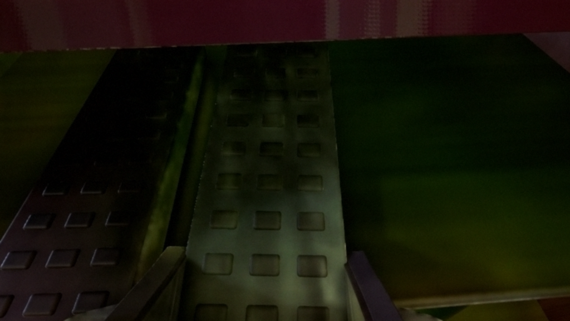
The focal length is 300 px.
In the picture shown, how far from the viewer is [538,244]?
0.12m

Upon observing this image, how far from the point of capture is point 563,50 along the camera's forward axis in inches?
7.71

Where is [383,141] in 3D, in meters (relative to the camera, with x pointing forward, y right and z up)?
(0.153, 0.049, 0.009)

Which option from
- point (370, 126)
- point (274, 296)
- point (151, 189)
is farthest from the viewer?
point (370, 126)

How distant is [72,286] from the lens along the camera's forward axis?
8.6 cm

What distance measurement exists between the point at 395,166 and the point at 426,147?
0.02 meters

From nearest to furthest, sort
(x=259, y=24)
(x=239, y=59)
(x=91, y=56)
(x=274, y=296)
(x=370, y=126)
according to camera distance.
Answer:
(x=259, y=24) < (x=274, y=296) < (x=239, y=59) < (x=370, y=126) < (x=91, y=56)

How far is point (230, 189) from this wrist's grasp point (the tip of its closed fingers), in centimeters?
2.9

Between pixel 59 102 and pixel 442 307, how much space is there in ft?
0.72

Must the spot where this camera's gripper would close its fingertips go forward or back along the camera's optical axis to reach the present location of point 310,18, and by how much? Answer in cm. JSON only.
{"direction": "back", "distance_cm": 7.5}

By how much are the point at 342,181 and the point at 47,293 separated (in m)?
0.11

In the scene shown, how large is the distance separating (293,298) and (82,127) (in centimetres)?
11.3

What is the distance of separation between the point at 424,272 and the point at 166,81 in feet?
0.46

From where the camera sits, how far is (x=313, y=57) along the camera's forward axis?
13.2 centimetres

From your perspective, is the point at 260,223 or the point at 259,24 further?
the point at 260,223

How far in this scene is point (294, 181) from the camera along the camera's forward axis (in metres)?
0.10

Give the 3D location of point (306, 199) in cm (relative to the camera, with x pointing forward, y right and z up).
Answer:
(9.5, 0.7, -1.2)

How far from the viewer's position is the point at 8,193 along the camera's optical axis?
0.433 ft

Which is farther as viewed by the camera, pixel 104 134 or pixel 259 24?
pixel 104 134

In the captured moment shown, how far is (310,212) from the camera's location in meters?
0.09

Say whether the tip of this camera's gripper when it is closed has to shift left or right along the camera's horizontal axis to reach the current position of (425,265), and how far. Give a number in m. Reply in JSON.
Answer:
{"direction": "right", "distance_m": 0.057}

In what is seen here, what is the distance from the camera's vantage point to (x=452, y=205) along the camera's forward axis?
0.420 feet

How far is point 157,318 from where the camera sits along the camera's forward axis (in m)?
0.07

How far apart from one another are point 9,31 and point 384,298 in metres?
0.07

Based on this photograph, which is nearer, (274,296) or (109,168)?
(274,296)

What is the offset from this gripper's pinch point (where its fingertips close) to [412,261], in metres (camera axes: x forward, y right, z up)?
(0.017, 0.053, -0.001)

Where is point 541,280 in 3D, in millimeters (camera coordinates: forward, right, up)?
(108, 91, -42)
